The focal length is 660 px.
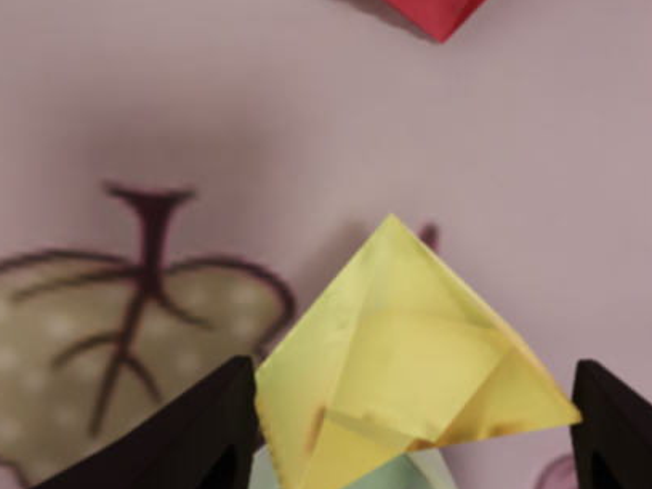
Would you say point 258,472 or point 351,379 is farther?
point 258,472

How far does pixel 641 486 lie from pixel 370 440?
6.3 centimetres

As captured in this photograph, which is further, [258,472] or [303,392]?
[258,472]

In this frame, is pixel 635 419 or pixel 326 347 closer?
pixel 635 419

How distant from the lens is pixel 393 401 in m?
0.110

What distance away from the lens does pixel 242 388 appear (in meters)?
0.109

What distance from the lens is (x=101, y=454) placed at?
0.262ft

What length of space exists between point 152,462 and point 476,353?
63 mm

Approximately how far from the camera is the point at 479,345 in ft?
0.395

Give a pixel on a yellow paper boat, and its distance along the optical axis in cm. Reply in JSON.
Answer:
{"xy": [370, 369], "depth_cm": 11.4}

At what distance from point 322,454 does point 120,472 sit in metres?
0.047

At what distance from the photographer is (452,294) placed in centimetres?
11.9

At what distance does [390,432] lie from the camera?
5.19 inches

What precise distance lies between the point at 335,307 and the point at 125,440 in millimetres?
40

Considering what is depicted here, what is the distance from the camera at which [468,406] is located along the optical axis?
126 millimetres

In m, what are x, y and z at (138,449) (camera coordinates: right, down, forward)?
(-0.022, 0.024, 0.081)

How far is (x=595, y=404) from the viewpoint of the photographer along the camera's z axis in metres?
0.096

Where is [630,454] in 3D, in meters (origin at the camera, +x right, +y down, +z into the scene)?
(0.039, 0.027, 0.081)
